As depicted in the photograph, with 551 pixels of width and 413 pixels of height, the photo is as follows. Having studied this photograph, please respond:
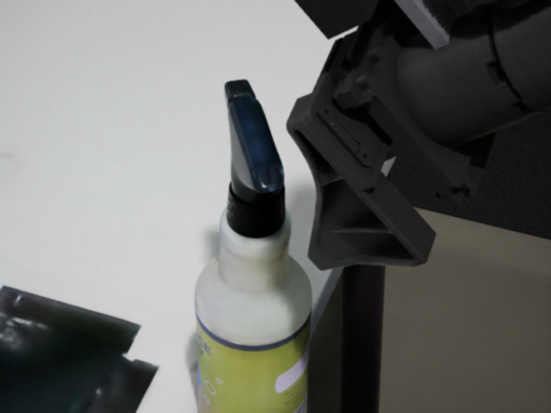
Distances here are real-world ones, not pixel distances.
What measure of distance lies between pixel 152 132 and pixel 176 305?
0.174 metres

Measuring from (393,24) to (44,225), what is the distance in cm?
46.8

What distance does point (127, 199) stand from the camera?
124.2 centimetres

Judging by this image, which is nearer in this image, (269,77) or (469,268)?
(269,77)

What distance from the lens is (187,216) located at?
123.1 cm

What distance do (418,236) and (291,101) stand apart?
0.499m

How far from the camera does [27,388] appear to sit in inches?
44.16

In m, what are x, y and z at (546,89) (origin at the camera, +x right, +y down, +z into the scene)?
(0.122, -0.053, 0.774)

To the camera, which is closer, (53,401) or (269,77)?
(53,401)

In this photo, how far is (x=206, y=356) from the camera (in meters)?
1.035

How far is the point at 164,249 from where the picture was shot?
3.963 ft

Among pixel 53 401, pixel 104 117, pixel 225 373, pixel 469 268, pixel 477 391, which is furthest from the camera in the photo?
pixel 469 268

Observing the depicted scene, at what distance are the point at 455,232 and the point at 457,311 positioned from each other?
0.444ft

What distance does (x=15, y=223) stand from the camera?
122.5 centimetres

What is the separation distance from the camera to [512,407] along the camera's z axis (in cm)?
205.7

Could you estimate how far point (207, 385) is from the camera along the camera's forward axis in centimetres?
105.4

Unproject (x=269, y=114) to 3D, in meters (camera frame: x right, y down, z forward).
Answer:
(-0.004, -0.070, 1.305)
